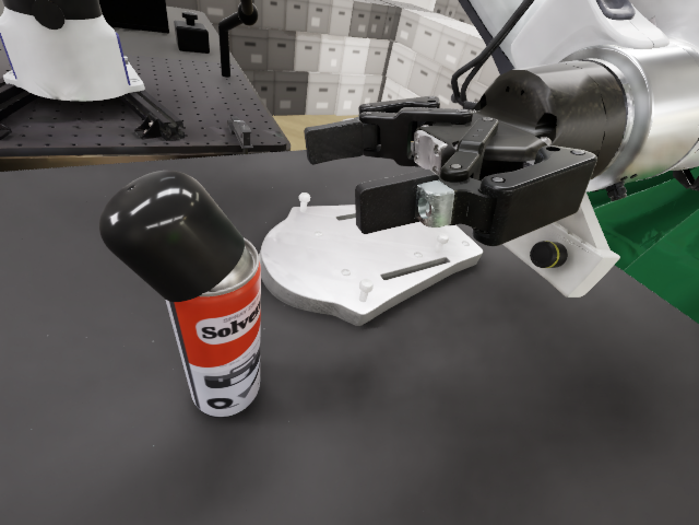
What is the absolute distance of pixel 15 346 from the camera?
27.7 centimetres

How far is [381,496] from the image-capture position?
246 millimetres

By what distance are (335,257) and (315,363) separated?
0.415ft

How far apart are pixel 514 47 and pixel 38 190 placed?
52.9 cm

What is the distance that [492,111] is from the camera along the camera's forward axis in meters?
0.213

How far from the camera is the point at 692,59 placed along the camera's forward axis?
0.192 metres

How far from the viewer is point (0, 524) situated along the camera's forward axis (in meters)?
0.201

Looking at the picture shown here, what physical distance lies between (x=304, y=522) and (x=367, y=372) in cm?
12.2

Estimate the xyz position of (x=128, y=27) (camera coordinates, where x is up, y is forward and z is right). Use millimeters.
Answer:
(680, 1003, -642)

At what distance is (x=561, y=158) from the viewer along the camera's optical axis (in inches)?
5.86

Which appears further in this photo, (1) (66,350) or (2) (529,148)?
(1) (66,350)

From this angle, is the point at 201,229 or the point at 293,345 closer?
the point at 201,229

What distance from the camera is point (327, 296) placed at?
34.7 cm

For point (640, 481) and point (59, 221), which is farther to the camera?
point (59, 221)

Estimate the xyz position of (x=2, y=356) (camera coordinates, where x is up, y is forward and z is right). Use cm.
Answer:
(-7.3, 27.0, -27.1)

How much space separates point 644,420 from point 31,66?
88.1 centimetres

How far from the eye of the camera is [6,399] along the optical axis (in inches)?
9.78

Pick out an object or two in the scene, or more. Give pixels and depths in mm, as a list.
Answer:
- black knobbed box (197, 39): 941 mm
- black can lid (179, 232): 153 mm
